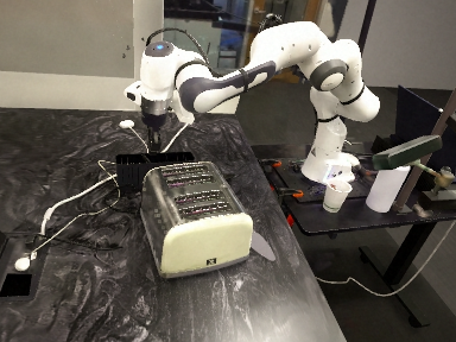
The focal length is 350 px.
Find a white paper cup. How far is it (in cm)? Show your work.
Pixel: (334, 206)
Endpoints: (334, 212), (340, 179)
Span in pixels = √((340 - 334)² + (212 - 179)²) = 34 px
Physical span ≈ 12.8 cm
Depth = focal length × physical span / span in pixels = 350 × 12.8 / 34 = 131.8 cm
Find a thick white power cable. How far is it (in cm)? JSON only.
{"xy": [51, 209], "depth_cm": 102.0}
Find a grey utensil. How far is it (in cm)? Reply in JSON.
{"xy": [263, 247], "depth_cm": 103.7}
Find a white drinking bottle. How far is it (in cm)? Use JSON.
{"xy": [382, 183], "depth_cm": 133.1}
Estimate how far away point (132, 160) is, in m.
1.191
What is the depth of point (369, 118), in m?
1.251
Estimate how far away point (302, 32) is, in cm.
91.8
